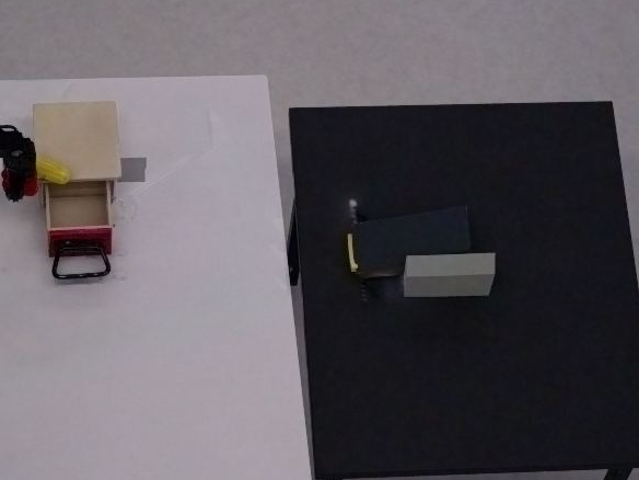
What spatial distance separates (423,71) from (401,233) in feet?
3.470

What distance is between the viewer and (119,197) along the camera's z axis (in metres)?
4.523

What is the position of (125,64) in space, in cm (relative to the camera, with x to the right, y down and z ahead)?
(-42.3, -38.3, 548.4)

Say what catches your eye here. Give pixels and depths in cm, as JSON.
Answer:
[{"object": "open drawer", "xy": [73, 225], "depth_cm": 448.2}, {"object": "dark navy box", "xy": [429, 233], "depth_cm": 454.9}]

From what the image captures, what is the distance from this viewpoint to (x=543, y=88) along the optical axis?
5.543 m

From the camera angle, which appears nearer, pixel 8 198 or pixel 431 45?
pixel 8 198

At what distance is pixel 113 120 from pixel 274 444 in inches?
25.60

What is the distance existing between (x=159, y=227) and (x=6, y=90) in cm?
39.4

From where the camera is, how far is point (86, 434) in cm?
431.1

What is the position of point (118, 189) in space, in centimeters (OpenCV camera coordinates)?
(-36.2, -9.2, 453.1)

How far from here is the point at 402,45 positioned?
556.4 cm

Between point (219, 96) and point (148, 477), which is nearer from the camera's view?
point (148, 477)

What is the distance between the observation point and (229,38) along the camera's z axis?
5535mm

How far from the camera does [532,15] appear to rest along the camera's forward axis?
5.627 metres

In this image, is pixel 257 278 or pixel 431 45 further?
pixel 431 45

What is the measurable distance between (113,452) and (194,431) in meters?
0.144

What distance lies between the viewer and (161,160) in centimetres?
456.4

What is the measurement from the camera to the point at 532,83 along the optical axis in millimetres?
5546
